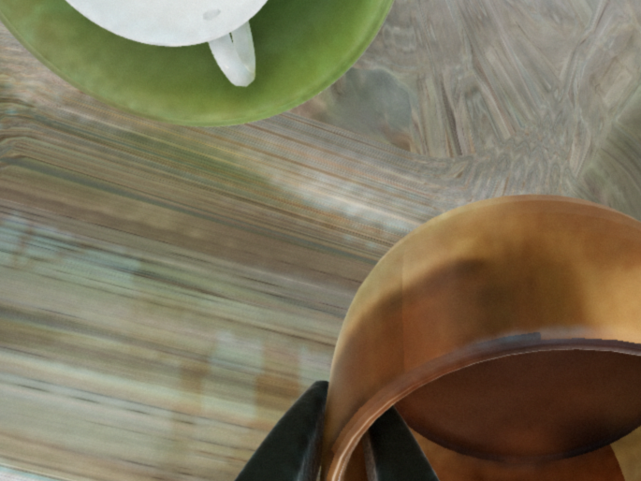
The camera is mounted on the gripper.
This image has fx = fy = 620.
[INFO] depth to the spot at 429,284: 136 mm.
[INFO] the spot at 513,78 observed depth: 297 mm.
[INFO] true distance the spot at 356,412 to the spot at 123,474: 114 mm.
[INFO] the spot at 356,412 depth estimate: 130 mm.
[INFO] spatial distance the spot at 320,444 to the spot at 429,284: 55 mm.
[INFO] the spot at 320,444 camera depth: 163 mm.
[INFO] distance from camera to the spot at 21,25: 226 mm.
